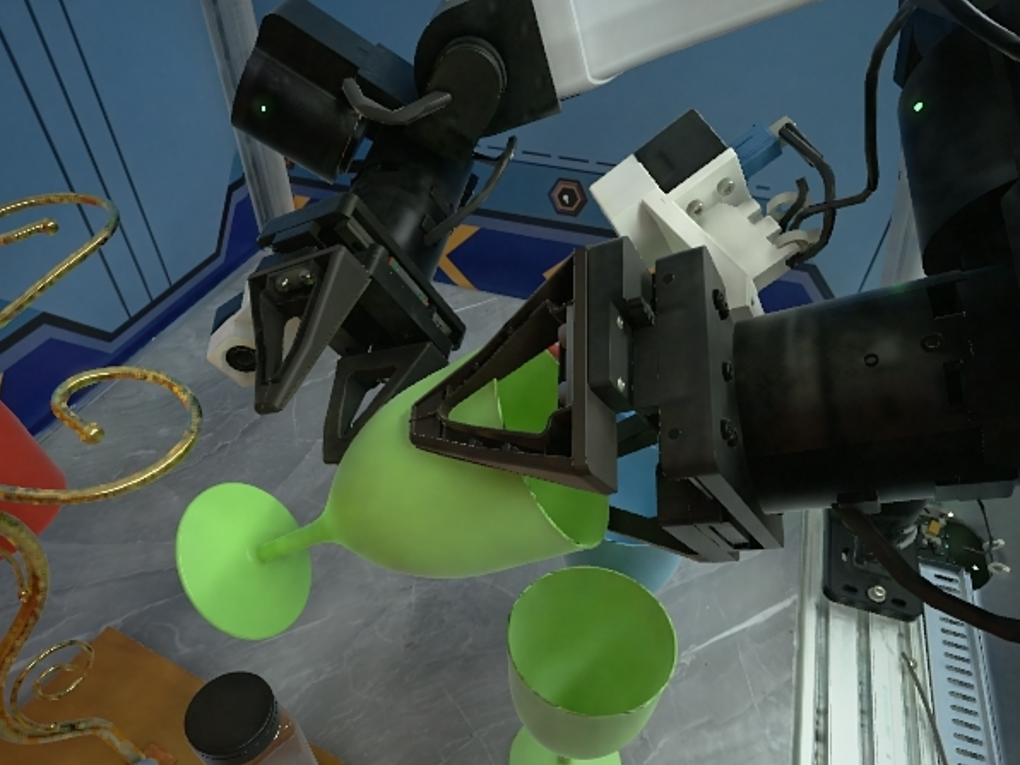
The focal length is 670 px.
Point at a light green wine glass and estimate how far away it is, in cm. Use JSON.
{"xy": [570, 639], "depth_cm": 39.6}
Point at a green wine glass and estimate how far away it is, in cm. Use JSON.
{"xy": [271, 570], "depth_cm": 31.7}
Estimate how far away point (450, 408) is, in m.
0.218
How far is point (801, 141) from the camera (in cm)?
22.1
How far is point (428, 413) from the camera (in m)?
0.220
